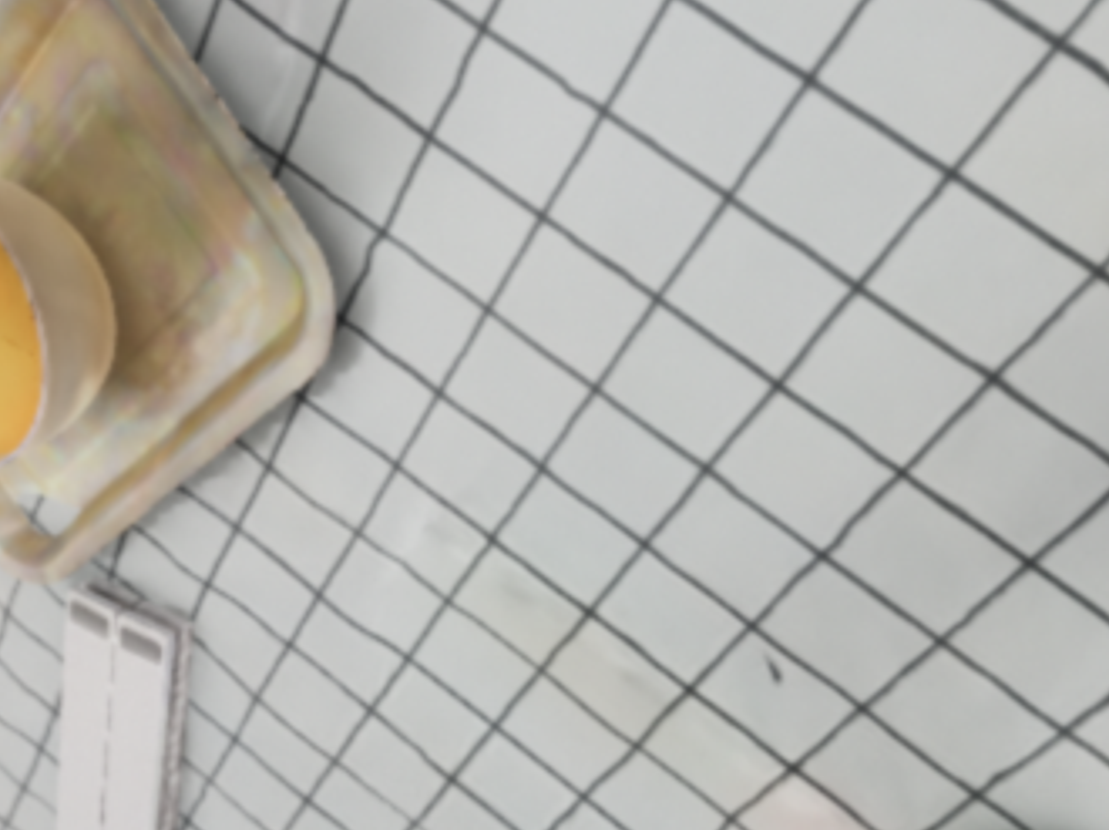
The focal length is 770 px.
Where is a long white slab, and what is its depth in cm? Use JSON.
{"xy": [115, 687], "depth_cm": 37.4}
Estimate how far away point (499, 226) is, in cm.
26.2
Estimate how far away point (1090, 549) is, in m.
0.232
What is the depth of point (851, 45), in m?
0.212
